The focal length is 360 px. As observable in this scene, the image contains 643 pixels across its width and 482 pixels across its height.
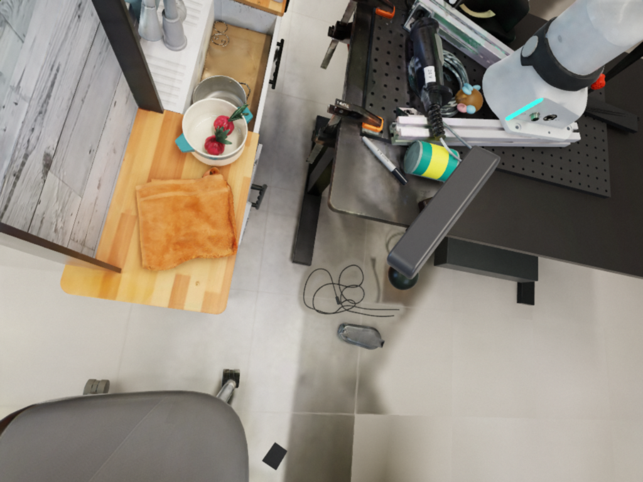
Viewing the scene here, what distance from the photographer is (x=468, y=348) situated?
1476 mm

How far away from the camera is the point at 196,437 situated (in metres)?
0.708

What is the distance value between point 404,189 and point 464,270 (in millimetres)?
864

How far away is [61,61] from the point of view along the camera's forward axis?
0.449 metres

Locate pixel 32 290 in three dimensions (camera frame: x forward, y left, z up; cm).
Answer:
(111.8, 89.3, -15.2)

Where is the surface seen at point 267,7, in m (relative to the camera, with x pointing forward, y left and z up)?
(0.865, 0.130, 0.560)

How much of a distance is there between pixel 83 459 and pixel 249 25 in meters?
1.014

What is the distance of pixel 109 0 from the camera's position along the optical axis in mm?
484

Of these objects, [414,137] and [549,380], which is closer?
[414,137]

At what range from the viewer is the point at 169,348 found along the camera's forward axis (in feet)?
3.897

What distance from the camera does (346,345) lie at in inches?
52.93

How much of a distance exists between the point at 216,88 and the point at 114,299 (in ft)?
1.766

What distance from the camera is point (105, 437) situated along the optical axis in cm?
66.9

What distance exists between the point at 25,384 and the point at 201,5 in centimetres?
115.9

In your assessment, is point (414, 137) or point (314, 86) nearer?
point (414, 137)

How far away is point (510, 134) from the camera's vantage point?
0.728m
